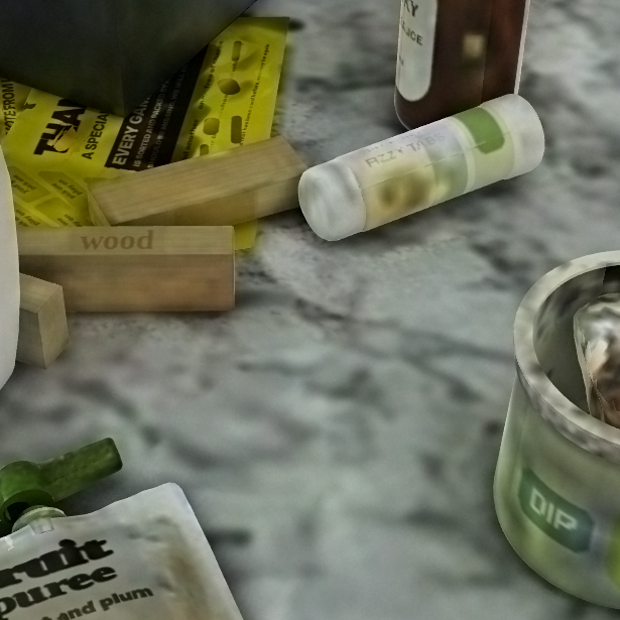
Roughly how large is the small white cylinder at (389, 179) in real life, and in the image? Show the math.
Actual size ~ 9.4 cm
Edges: (302, 211), (541, 124)
Size in pixels = sqrt((541 - 302)**2 + (211 - 124)**2) = 254 px
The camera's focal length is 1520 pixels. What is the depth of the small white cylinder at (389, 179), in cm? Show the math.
Distance from the camera = focal length * actual size / size in pixels = 1520 * 9.4 / 254 = 56.3 cm
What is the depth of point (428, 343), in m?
0.501
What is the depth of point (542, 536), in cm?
41.8
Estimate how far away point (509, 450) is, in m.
0.427
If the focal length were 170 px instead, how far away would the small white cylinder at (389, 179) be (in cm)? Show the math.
Distance from the camera = focal length * actual size / size in pixels = 170 * 9.4 / 254 = 6.3 cm
